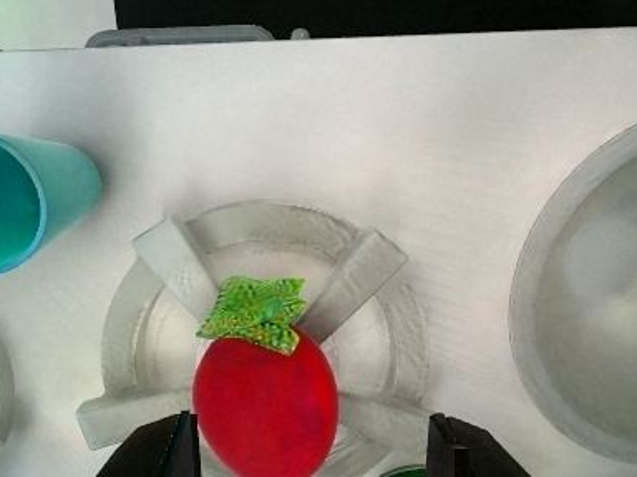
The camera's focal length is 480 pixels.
Checking: how far is the surface at (x=516, y=471) from the surface at (x=111, y=404), in cm? Just the number. -> 14.1
the depth at the surface at (x=380, y=312), in cm? Just the number. -> 19.9
Which lies at the greater depth: the red vegetable at (x=247, y=361) or the surface at (x=516, y=471)? -> red vegetable at (x=247, y=361)
Work out how far the surface at (x=380, y=312) is from the red vegetable at (x=247, y=361). In cm, please. Just the number. -> 7.2
Looking at this photo, what's the depth of the surface at (x=629, y=378), in cm? Just the number. -> 25.4
Check: the surface at (x=140, y=151) nearer than 9.9 cm to camera? -> No
Does the surface at (x=83, y=395) lie beyond 40 cm of the camera? -> No
